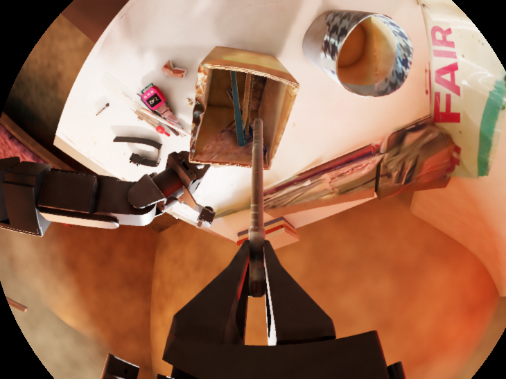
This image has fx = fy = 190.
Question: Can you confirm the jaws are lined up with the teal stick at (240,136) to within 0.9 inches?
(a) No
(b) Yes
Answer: (a)

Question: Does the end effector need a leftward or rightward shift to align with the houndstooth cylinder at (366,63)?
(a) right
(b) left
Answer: (a)

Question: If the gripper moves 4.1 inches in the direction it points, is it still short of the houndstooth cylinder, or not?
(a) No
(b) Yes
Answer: (b)

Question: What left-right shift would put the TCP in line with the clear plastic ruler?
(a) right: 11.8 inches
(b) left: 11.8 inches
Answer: (b)

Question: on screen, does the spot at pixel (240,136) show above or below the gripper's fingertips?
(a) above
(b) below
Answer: (a)

